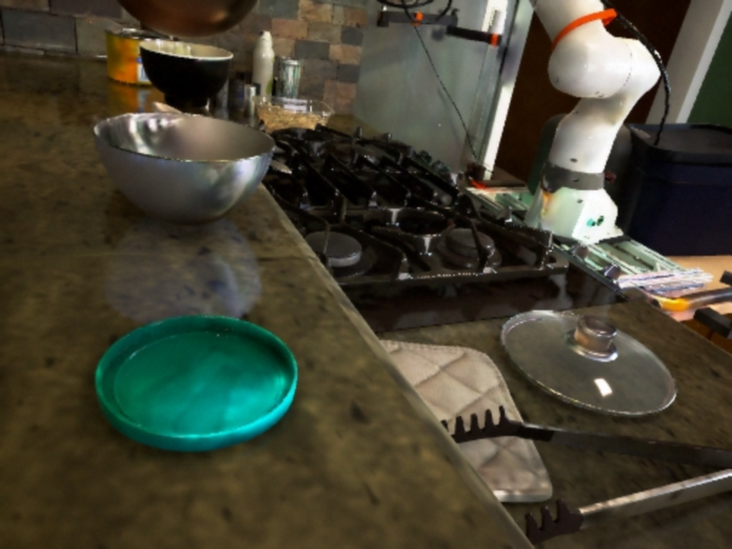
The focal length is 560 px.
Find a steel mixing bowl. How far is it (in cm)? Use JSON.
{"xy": [156, 152], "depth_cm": 43.9}
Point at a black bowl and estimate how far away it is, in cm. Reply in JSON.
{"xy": [185, 79], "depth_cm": 67.0}
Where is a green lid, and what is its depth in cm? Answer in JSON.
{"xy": [198, 356], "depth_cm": 27.5}
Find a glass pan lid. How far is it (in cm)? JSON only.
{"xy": [604, 368], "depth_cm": 58.9}
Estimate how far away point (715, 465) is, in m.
0.503
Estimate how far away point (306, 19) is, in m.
1.481
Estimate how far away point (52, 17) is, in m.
0.837
